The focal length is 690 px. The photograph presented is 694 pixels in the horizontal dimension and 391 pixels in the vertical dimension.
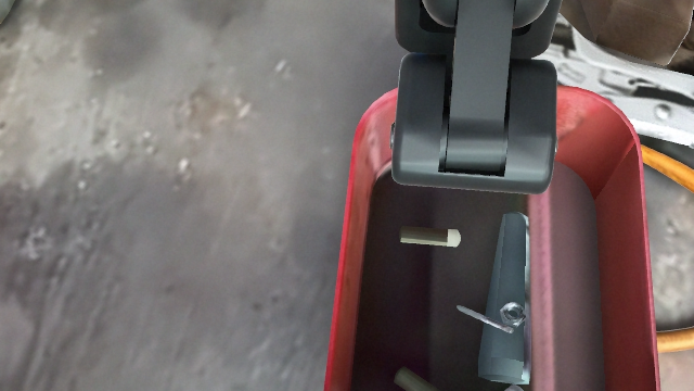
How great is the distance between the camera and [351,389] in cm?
31.4

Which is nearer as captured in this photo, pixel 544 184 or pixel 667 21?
pixel 544 184

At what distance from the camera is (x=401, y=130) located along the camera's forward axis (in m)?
0.12

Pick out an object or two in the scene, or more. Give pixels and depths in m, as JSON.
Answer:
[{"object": "thin metal rod", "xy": [478, 317], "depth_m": 0.316}, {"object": "small grey cylinder", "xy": [418, 237], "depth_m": 0.339}, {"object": "small nut", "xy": [518, 307], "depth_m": 0.310}]

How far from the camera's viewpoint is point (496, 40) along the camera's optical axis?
0.12 meters

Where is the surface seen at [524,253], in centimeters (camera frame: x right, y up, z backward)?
(8.4, -2.8, -32.9)

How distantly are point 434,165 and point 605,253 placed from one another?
0.765ft

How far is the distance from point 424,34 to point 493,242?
0.647 ft

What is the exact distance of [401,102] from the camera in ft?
0.39

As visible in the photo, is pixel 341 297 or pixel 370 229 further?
pixel 370 229

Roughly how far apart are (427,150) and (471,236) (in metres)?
0.23

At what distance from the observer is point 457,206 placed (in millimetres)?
345

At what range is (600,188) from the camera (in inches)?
13.15

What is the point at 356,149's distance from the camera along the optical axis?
306 mm

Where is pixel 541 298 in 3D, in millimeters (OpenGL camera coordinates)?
(91, -48, -324)

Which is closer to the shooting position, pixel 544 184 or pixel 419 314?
pixel 544 184

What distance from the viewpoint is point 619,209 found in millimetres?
309

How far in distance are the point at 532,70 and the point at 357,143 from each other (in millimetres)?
191
